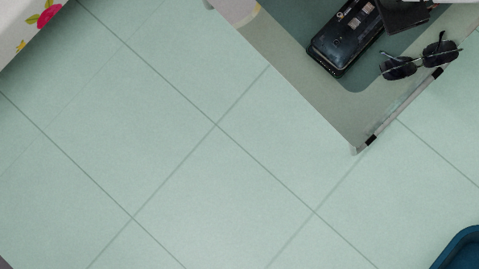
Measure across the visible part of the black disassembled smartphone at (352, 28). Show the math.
Physical size ≈ 7.2 cm
Edges: (336, 13), (367, 42)
Apparent size = sqrt((367 - 336)^2 + (42 - 13)^2) = 42 px
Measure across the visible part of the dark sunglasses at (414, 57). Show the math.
Physical size ≈ 13.2 cm
Edges: (380, 68), (455, 44)
Apparent size = sqrt((455 - 380)^2 + (68 - 44)^2) = 79 px
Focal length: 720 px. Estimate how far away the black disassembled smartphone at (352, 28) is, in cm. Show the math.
Depth = focal length * physical size / apparent size = 720 * 7.2 / 42 = 123.4 cm
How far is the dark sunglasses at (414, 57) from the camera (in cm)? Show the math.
Depth = focal length * physical size / apparent size = 720 * 13.2 / 79 = 120.3 cm
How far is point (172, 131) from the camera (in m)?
1.767
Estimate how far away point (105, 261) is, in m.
1.709
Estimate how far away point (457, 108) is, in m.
1.733
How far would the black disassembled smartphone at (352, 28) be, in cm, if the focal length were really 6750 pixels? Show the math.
Depth = focal length * physical size / apparent size = 6750 * 7.2 / 42 = 1157.1 cm
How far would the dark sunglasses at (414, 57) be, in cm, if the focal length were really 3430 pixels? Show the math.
Depth = focal length * physical size / apparent size = 3430 * 13.2 / 79 = 573.1 cm
